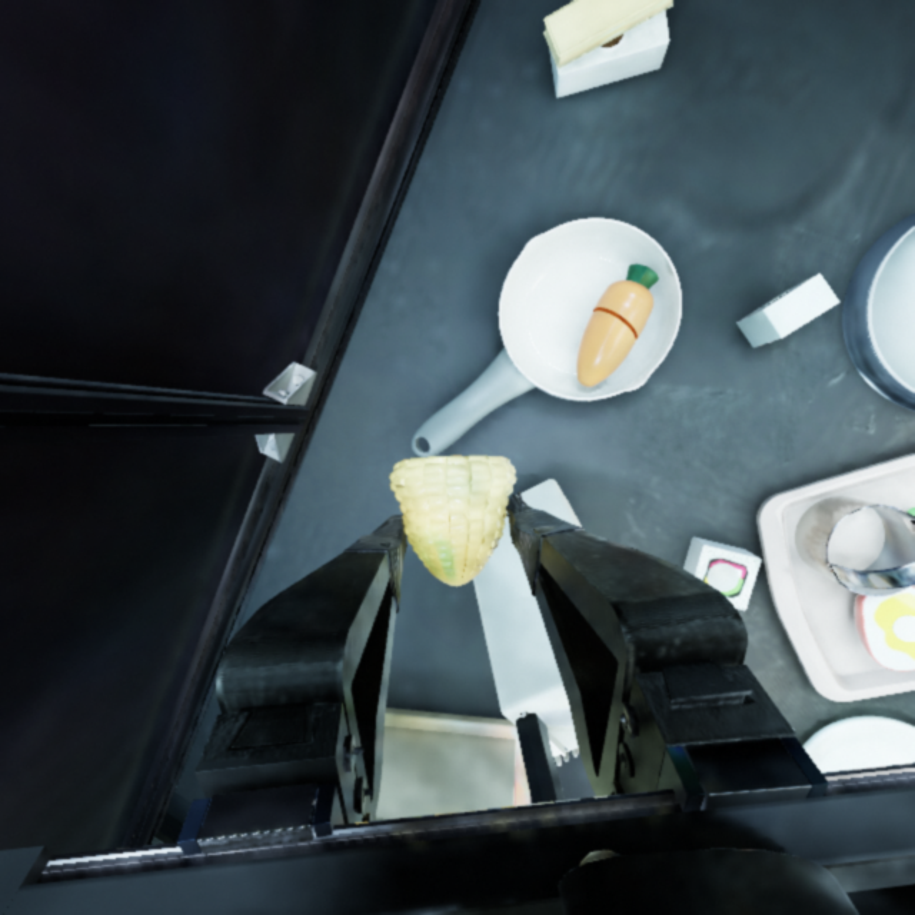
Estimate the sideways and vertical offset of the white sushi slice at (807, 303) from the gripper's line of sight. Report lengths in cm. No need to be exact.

Right: 22 centimeters, up: 4 centimeters

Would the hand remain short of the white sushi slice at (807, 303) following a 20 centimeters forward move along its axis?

No

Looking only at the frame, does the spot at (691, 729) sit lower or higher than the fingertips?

Lower

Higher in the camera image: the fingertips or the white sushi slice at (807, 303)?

The white sushi slice at (807, 303)

